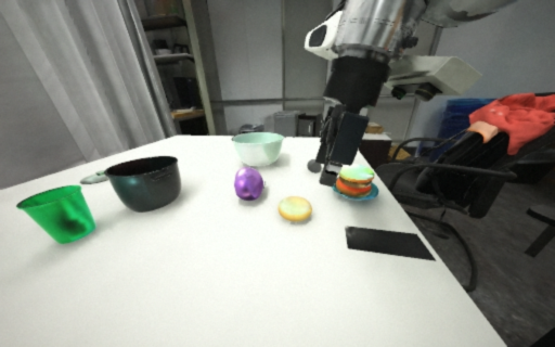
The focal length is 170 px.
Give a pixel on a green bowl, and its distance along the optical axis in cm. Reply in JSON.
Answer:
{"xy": [254, 154], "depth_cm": 47.6}

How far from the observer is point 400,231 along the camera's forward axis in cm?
26.3

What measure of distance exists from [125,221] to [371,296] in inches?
15.88

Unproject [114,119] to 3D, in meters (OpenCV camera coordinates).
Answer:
(-0.817, -0.269, 0.834)

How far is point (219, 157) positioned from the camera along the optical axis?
23.69 inches

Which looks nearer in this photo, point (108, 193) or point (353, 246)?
point (353, 246)

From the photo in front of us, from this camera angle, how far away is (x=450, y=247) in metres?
1.142

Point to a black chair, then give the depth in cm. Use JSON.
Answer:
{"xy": [474, 197], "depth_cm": 82.4}

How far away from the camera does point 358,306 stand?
6.84 inches

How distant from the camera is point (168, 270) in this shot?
21.6cm

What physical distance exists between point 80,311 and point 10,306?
8.7 centimetres

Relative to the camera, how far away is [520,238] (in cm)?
119.6

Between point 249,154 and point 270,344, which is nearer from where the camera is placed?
point 270,344

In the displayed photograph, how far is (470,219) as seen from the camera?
1.377m

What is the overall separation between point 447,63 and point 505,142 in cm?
94.9

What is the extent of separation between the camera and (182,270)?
21.6 cm

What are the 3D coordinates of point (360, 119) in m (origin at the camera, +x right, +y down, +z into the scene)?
(0.091, -0.059, 0.184)

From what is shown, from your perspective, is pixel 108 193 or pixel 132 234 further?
pixel 108 193

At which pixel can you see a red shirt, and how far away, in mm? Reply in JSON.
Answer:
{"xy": [515, 119], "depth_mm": 701}

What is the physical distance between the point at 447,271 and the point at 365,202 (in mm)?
148

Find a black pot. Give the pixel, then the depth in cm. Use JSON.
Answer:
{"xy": [143, 192], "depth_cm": 30.7}
